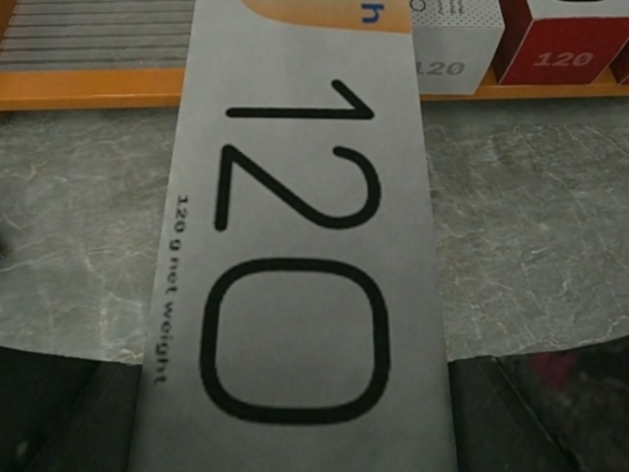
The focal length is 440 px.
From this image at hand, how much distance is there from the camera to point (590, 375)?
4.1 cm

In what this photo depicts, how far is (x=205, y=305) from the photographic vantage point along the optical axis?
7.0cm

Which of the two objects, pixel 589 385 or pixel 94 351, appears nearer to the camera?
pixel 589 385

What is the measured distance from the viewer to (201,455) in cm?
6.3

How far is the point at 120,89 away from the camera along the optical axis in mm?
221

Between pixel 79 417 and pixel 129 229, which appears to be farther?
pixel 129 229

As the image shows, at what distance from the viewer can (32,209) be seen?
0.728 feet

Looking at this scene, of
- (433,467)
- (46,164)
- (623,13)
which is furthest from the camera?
(46,164)

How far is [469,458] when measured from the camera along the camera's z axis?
63mm

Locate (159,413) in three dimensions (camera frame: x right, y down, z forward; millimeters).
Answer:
(-23, 26, 65)

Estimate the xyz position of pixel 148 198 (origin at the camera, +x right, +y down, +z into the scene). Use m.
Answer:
(-0.085, -0.019, 0.226)

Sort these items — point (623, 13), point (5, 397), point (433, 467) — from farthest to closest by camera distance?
point (623, 13) → point (433, 467) → point (5, 397)

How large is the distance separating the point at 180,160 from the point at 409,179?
41mm

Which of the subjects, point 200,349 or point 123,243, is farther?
point 123,243

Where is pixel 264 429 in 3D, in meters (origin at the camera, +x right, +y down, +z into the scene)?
(-0.007, 0.028, 0.064)

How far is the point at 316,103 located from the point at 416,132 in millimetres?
19

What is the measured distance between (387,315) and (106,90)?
0.684 ft

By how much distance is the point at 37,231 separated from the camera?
0.217 meters

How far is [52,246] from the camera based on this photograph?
0.701 ft

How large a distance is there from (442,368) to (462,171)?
186mm

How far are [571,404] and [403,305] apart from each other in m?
0.030

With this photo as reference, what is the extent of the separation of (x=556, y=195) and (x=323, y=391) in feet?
0.686

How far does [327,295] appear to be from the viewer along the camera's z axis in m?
0.071
